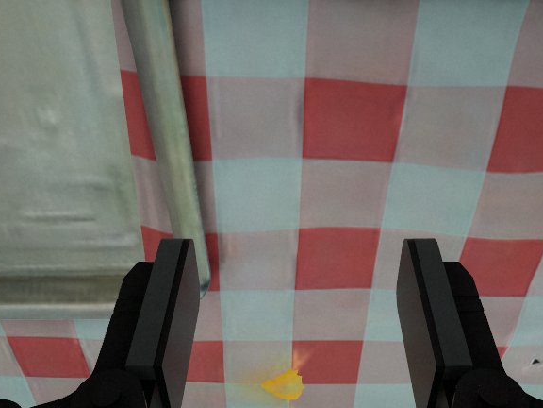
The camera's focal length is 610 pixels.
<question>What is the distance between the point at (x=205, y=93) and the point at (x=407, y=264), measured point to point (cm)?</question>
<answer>14.0 centimetres</answer>
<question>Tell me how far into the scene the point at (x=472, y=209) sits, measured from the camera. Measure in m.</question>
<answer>0.278 metres</answer>
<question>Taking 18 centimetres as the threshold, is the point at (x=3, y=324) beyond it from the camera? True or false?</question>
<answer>true</answer>
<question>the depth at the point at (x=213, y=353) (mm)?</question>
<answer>348 millimetres</answer>
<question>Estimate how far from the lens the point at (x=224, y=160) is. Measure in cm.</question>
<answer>26.7 centimetres</answer>
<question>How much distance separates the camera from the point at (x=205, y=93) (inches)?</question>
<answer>9.8 inches</answer>
